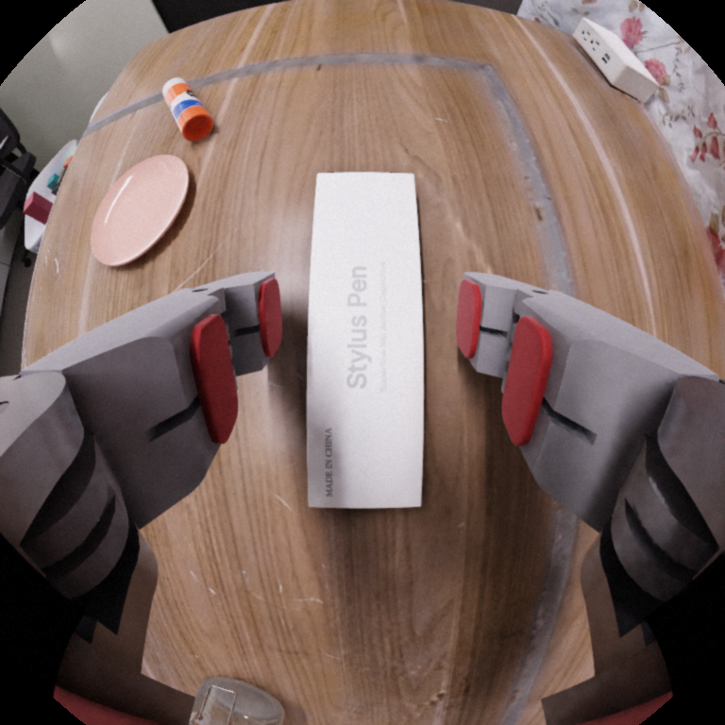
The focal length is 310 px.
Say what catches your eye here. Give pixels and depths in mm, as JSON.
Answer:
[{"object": "long white box", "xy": [375, 423], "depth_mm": 153}, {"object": "pink disc", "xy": [140, 217], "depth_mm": 180}]

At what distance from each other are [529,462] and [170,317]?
0.289ft

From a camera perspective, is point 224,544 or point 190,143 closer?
point 224,544

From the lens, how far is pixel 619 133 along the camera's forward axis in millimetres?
189

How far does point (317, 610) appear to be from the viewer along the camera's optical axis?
0.522 ft

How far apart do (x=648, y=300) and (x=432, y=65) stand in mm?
279

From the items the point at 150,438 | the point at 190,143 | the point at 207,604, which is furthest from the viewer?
the point at 190,143

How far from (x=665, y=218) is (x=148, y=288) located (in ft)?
1.48

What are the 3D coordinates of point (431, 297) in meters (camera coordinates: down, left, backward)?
(-0.037, -0.040, -0.175)

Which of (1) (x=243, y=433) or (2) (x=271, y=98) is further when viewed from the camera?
(2) (x=271, y=98)

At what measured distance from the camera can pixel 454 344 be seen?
17.2 cm

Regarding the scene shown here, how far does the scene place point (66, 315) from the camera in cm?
17.8

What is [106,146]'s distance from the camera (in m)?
0.19

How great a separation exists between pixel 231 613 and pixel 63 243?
1.134 ft

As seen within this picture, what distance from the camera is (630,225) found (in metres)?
0.18

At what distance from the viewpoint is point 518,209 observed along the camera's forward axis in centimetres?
17.9

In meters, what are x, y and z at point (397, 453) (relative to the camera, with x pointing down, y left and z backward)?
(0.045, -0.018, -0.152)

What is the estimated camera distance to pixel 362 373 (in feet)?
0.51
